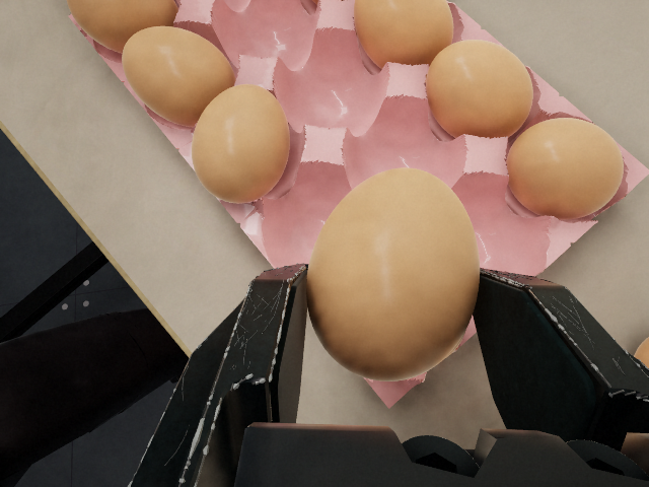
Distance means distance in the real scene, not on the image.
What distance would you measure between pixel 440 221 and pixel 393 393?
9.2 centimetres

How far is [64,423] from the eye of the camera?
0.323 m

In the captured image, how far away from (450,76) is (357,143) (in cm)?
4.8

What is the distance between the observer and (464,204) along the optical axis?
7.29 inches

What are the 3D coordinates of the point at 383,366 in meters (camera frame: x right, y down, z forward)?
(0.012, 0.025, 0.085)

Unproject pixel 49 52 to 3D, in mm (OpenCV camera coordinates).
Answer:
(-152, -106, 231)

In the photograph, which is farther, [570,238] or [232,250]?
[232,250]

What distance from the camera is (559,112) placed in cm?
17.9

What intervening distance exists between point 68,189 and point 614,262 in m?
0.262

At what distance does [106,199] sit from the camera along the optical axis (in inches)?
8.14

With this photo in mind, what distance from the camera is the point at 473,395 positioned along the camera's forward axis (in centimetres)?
17.6

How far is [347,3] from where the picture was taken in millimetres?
191

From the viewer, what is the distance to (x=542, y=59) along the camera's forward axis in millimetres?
218

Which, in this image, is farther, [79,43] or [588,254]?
[79,43]

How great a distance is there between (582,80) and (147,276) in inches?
9.32

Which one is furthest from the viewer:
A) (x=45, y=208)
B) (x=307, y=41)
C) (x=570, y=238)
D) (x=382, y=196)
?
(x=45, y=208)

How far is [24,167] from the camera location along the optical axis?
1120 millimetres
